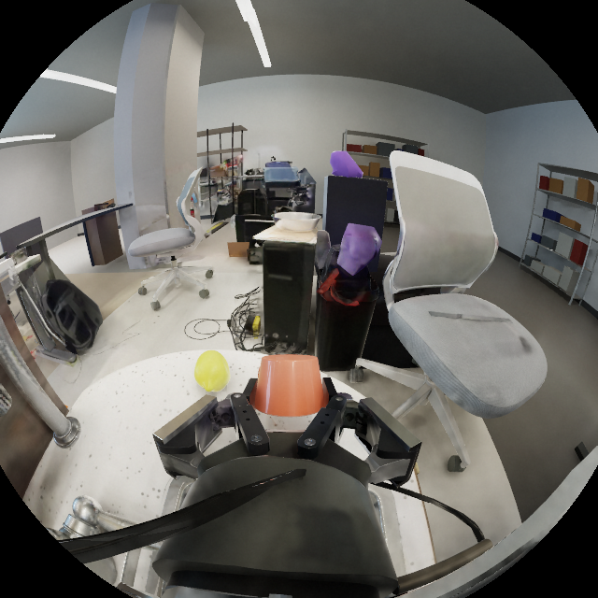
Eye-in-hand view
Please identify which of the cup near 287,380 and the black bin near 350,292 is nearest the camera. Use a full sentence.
Comparing the cup near 287,380 and the black bin near 350,292, the smaller distance from the camera belongs to the cup.
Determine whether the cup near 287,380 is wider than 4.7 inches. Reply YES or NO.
NO
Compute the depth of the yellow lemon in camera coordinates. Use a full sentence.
Relative to the camera, the yellow lemon sits at a depth of 8.8 inches.
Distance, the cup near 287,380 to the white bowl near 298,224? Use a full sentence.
Between the cup near 287,380 and the white bowl near 298,224, the distance is 33.6 inches.
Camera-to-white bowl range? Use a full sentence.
Seen from the camera, the white bowl lies at a depth of 36.7 inches.
